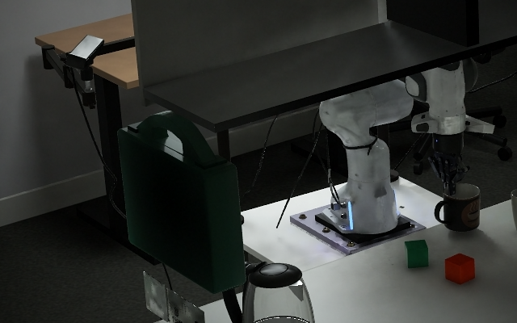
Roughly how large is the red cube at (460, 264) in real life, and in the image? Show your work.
True span ≈ 7.8 cm
Edge pixels: (460, 253), (460, 285)
Span in the image = 285 - 253 = 32 px
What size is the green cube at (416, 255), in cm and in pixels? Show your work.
True span ≈ 6.6 cm
Edge pixels: (415, 240), (417, 267)
Span in the image = sqrt((417 - 415)^2 + (267 - 240)^2) = 27 px
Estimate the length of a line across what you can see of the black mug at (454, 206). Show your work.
True span ≈ 11.3 cm
Edge pixels: (435, 206), (479, 208)
Span in the image = sqrt((479 - 435)^2 + (208 - 206)^2) = 44 px
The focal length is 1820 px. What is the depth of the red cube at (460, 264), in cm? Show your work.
Depth = focal length * true span / span in the image = 1820 * 7.8 / 32 = 443.6 cm
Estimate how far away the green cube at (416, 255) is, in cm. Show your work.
Depth = focal length * true span / span in the image = 1820 * 6.6 / 27 = 444.9 cm
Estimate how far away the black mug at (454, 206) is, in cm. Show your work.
Depth = focal length * true span / span in the image = 1820 * 11.3 / 44 = 467.4 cm
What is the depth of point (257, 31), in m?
3.705
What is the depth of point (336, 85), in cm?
349.8
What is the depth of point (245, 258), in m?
5.039
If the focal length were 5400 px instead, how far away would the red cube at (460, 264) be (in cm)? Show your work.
Depth = focal length * true span / span in the image = 5400 * 7.8 / 32 = 1316.2 cm
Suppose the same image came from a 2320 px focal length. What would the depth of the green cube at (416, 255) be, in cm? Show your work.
Depth = focal length * true span / span in the image = 2320 * 6.6 / 27 = 567.1 cm
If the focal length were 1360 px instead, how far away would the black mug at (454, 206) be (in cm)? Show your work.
Depth = focal length * true span / span in the image = 1360 * 11.3 / 44 = 349.3 cm
